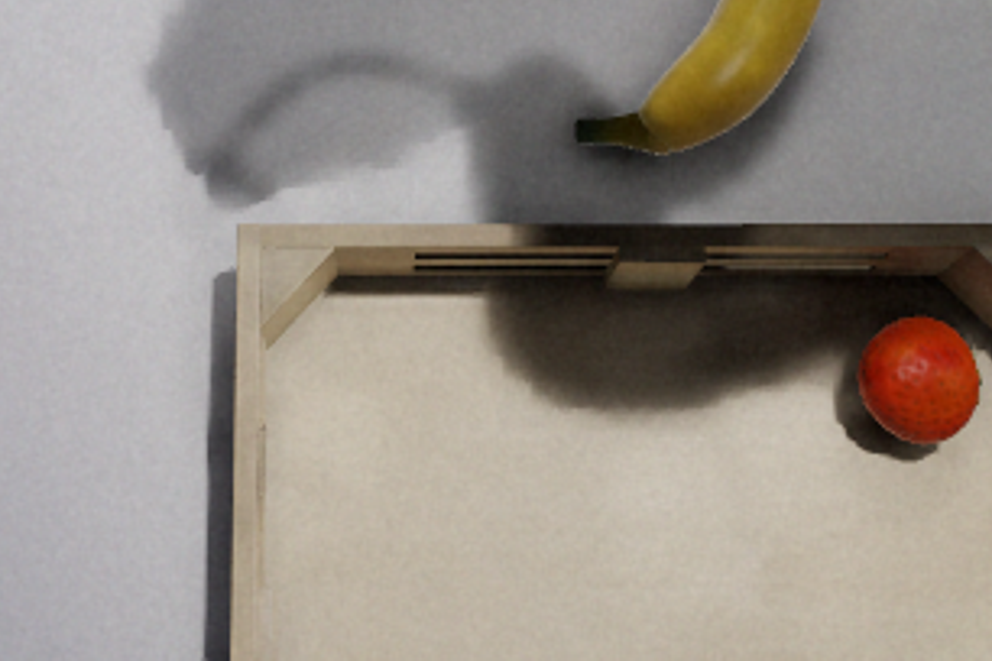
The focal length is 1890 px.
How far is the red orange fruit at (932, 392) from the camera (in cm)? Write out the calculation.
Physical size ≈ 4.3 cm
Edges: (875, 335), (965, 425)
Apparent size = √((965 - 875)² + (425 - 335)²) = 127 px
Distance from the camera = focal length · physical size / apparent size = 1890 · 4.3 / 127 = 64.0 cm
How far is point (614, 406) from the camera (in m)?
0.70
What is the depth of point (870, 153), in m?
0.73
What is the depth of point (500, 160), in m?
0.74
